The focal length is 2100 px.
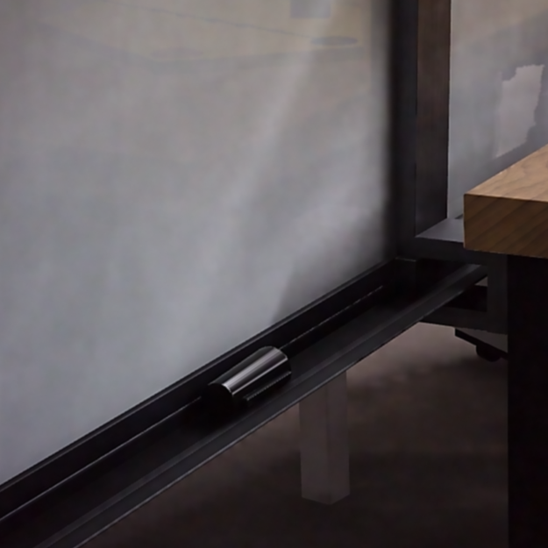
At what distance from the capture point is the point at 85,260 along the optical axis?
60.7 centimetres

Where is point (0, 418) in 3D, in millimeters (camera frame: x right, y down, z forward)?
(-75, 40, 579)

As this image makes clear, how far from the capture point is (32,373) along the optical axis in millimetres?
590

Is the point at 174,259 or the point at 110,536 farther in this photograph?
the point at 110,536

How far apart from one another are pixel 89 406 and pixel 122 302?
3.3 cm

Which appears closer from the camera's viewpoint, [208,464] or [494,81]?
[494,81]

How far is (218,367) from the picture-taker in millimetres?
680

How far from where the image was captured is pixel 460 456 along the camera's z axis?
2.393 meters

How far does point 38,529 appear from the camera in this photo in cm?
58.8

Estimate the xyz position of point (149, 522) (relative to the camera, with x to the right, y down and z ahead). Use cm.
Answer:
(-13.3, 26.6, 224.5)

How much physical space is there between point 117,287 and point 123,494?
64 millimetres

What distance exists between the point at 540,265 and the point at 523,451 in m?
0.070

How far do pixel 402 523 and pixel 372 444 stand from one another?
9.07 inches

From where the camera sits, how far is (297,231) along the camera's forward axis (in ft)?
2.372

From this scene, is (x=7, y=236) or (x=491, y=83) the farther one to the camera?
(x=491, y=83)

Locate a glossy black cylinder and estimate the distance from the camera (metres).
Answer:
(239,382), 0.666 metres

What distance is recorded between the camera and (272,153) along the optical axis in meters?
0.699

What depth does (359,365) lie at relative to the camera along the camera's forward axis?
270.5 cm
